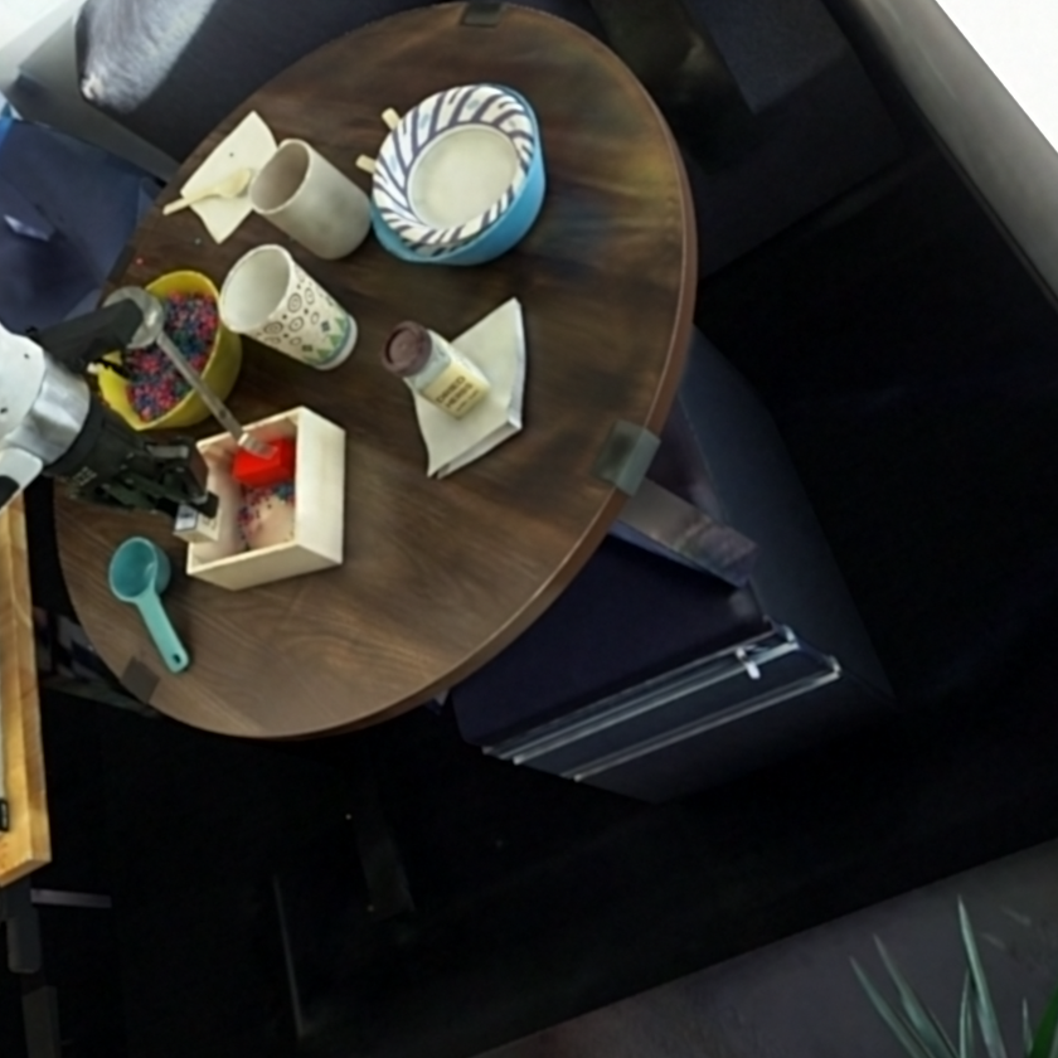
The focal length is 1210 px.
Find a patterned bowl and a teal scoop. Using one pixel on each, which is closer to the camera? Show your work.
Patterned bowl: at (488, 136), depth ≈ 109.4 cm
Teal scoop: at (137, 561), depth ≈ 122.5 cm
Compare the depths: 109.4 < 122.5
Answer: patterned bowl
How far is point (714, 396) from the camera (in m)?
1.666
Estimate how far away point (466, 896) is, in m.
2.057
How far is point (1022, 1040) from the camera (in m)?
1.217
